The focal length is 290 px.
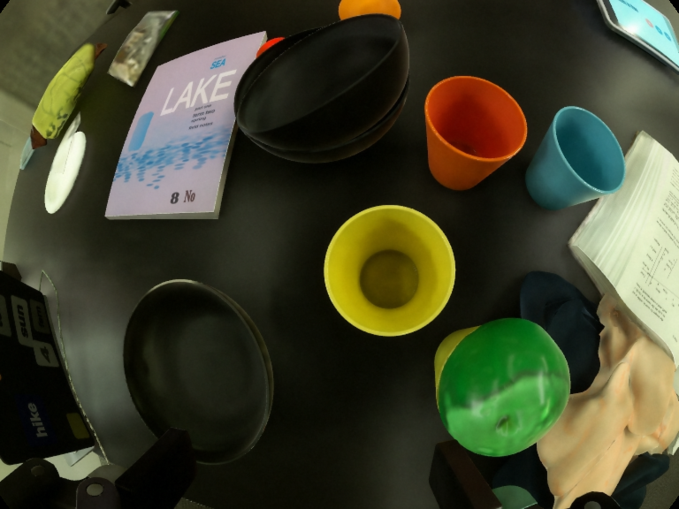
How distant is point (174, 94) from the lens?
1.055ft

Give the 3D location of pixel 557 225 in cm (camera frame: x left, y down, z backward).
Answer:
(-21.4, -2.8, -22.4)

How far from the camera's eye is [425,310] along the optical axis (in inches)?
6.85

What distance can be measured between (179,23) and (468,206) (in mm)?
646

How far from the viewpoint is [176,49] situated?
0.37 meters

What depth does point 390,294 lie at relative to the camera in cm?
24.0

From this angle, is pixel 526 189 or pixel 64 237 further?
pixel 64 237

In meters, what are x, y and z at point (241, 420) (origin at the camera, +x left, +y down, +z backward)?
(0.094, 0.159, -0.233)

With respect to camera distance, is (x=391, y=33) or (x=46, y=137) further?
(x=46, y=137)

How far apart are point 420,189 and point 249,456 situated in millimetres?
319

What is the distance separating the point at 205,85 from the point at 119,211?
206 millimetres

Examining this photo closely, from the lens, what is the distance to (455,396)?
0.403 ft

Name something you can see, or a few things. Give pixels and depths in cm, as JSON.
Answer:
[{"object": "white plate", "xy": [62, 186], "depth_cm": 36.9}, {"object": "blue cup", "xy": [595, 162], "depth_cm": 17.8}, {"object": "yellow cup", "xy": [378, 277], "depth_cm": 24.3}, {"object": "black bowl", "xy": [347, 94], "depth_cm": 16.0}, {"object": "green sphere", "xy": [498, 416], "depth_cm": 10.2}, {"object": "purple book", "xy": [176, 98], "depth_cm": 31.9}]

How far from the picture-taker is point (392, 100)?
189 millimetres

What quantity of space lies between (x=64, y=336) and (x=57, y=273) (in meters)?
0.11

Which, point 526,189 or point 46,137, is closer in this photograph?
point 526,189

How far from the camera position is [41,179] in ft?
1.35

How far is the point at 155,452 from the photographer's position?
0.198ft
